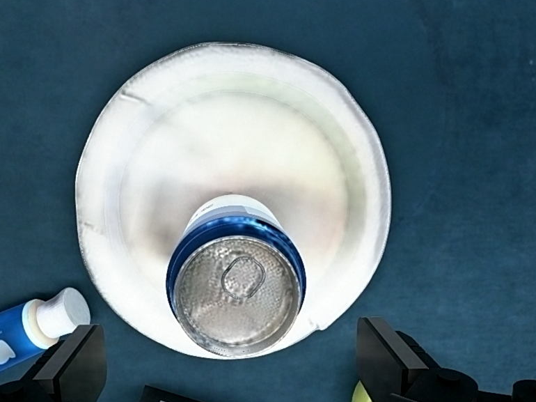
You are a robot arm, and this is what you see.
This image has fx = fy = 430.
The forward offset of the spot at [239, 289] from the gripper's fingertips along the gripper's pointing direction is 35 mm.
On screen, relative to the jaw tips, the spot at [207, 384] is lower.
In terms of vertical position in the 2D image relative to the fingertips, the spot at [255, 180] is further up.
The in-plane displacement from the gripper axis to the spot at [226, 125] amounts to 2 mm to the left and 80 mm up.
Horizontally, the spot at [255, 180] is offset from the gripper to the right.
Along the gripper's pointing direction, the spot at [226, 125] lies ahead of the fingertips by 144 mm.
